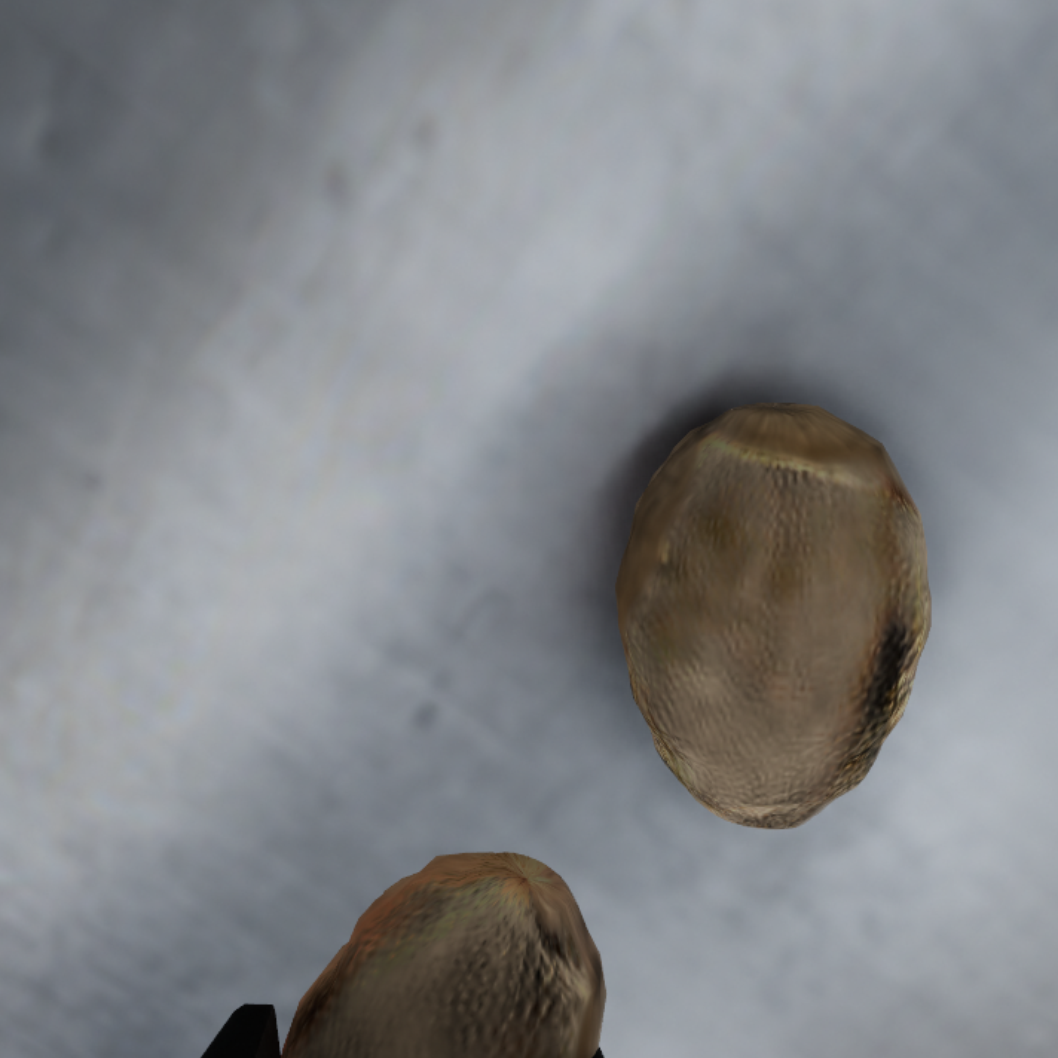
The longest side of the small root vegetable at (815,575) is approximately 2 inches.
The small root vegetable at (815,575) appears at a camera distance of 5 inches.
